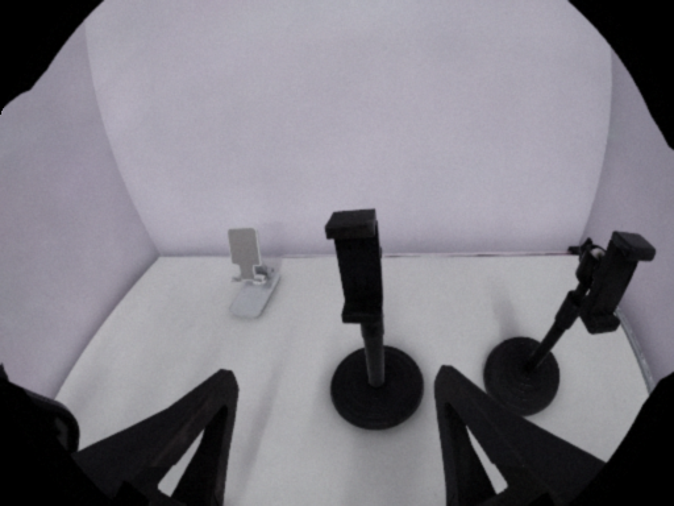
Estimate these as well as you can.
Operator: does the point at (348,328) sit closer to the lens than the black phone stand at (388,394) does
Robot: No.
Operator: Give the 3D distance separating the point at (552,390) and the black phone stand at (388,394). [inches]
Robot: 8.2
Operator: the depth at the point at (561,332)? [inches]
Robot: 6.4
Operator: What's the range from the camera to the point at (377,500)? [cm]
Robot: 16.3
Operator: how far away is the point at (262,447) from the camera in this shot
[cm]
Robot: 22.4
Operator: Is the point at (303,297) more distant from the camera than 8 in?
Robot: Yes.
